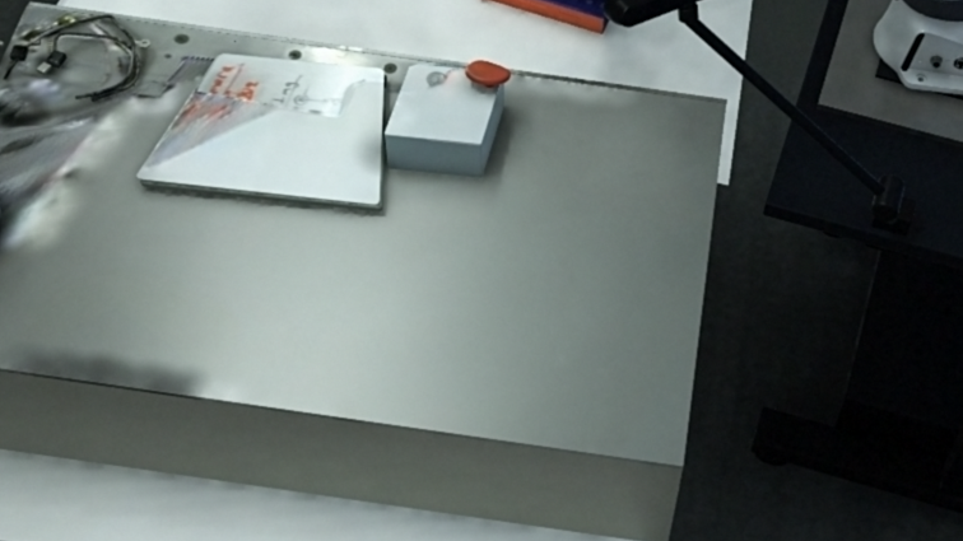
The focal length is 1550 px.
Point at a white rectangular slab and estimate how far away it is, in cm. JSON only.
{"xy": [308, 134], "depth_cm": 176.5}
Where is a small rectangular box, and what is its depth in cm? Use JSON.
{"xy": [445, 125], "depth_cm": 172.7}
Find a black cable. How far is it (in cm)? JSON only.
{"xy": [56, 56], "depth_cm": 181.4}
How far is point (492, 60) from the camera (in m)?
2.132
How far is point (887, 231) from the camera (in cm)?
208.6
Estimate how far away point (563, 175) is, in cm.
177.6
